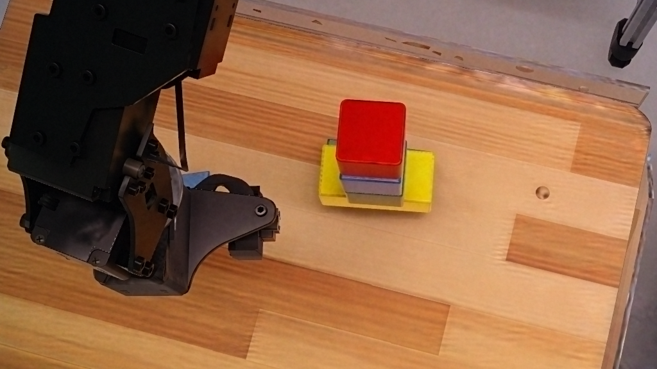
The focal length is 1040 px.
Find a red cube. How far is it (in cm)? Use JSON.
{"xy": [376, 155], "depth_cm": 45.5}
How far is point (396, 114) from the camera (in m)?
0.458
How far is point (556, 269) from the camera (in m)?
0.585
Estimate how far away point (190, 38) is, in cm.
30.4
